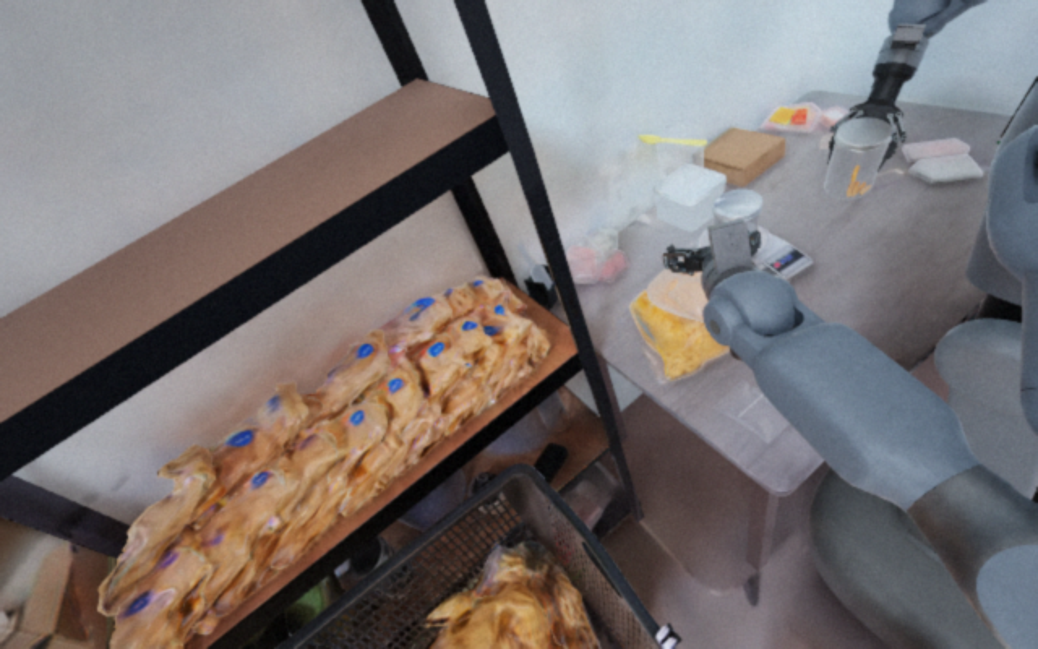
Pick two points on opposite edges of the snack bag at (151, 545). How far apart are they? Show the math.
Actual size ~ 7.8 cm
Endpoints: (133, 523), (165, 562)
Size in pixels = sqrt((165 - 133)**2 + (562 - 523)**2) = 50 px
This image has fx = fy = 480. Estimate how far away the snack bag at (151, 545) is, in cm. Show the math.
Depth = focal length * actual size / size in pixels = 480 * 7.8 / 50 = 74.9 cm
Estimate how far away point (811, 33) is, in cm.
133.4
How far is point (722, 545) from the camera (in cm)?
135.9
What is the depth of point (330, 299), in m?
0.92
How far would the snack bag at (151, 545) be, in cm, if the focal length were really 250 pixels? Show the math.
Depth = focal length * actual size / size in pixels = 250 * 7.8 / 50 = 39.0 cm
